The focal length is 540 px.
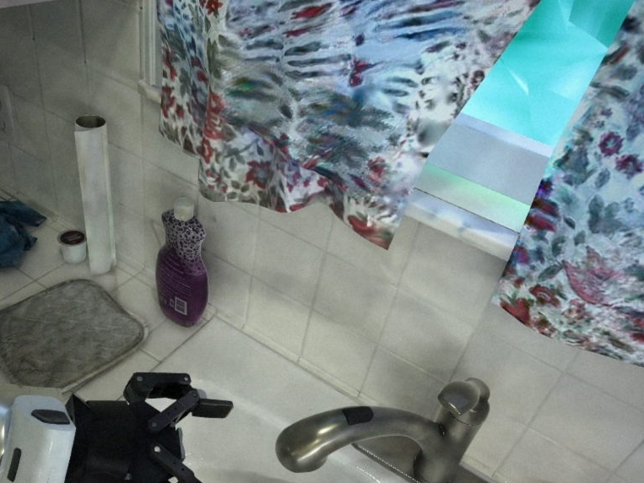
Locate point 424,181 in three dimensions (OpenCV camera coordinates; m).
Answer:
(0.124, -0.071, 0.651)

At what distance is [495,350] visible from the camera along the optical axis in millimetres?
678

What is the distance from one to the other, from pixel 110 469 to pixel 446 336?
436 millimetres

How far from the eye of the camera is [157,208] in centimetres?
88.4

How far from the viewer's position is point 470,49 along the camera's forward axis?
48.4 cm

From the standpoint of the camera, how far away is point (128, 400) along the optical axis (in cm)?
51.2

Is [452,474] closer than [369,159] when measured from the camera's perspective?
No

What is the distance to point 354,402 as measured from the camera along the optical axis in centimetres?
83.4

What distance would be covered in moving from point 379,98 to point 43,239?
751 millimetres

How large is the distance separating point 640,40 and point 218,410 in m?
0.500

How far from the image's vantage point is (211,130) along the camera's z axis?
1.963 ft

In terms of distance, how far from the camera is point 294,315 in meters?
0.837

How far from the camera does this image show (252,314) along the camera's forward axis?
0.887 m

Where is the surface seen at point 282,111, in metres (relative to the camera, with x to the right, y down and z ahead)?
(-0.042, -0.136, 0.570)

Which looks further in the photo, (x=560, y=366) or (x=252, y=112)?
(x=560, y=366)

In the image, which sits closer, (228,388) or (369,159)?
(369,159)

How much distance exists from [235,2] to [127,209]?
1.647ft
